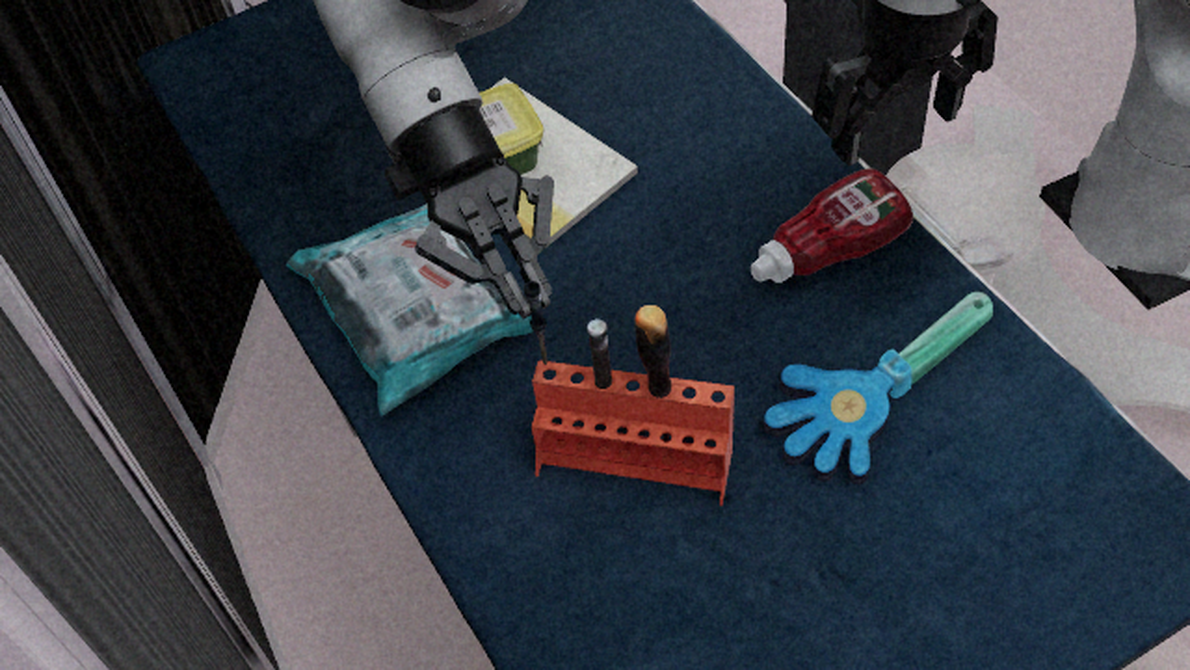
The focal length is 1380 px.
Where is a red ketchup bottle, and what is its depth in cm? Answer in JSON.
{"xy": [813, 237], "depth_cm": 136.5}
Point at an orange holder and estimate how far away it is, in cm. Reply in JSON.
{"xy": [631, 445], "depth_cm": 125.5}
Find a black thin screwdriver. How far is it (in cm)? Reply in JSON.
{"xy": [536, 315], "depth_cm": 113.4}
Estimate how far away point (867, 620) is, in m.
1.17
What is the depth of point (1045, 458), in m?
1.25
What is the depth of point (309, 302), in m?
1.42
